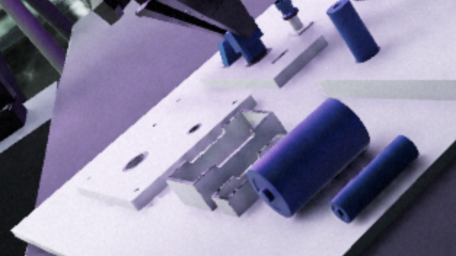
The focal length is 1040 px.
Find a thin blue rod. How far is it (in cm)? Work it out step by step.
Pixel: (344, 200)
Opposite edges: (336, 215), (412, 141)
Span in the image = √((412 - 336)² + (215 - 141)²) = 106 px
Real span ≈ 5.2 cm
Distance from the camera = focal length · real span / span in the image = 1040 · 5.2 / 106 = 51.0 cm
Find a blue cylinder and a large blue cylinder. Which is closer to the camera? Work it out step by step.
Blue cylinder: pixel (354, 34), depth ≈ 60.5 cm
Large blue cylinder: pixel (290, 182), depth ≈ 51.6 cm
Compare the depths: 51.6 < 60.5
Answer: large blue cylinder
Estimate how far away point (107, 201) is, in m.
0.708
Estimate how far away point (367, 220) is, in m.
0.483
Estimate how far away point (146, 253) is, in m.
0.599
